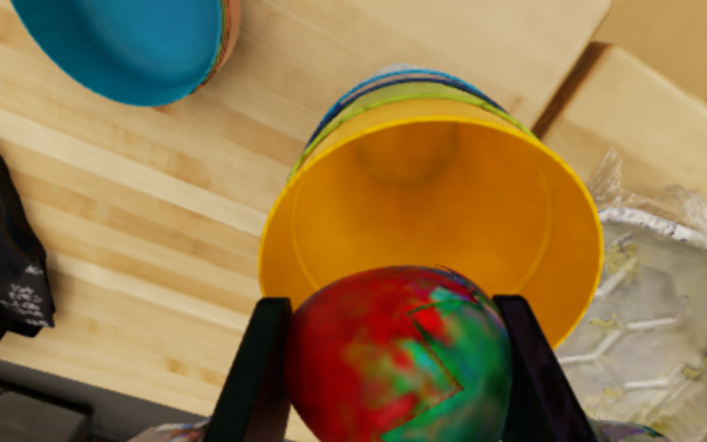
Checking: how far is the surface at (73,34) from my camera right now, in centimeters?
27.0 centimeters
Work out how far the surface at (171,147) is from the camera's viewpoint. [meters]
0.344 meters
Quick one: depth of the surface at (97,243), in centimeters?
39.6 centimeters
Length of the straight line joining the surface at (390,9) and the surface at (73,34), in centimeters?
20.7 centimeters
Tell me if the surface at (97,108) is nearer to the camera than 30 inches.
Yes
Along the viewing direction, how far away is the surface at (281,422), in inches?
2.8 inches
